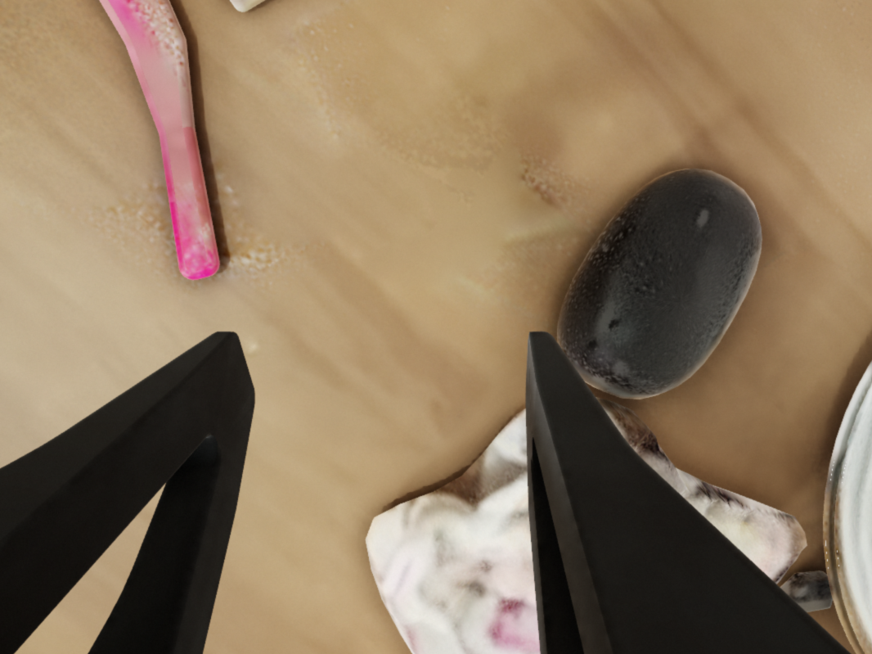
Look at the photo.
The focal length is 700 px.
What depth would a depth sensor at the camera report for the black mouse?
25 cm
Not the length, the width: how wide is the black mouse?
6 cm
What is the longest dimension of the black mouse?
9 cm
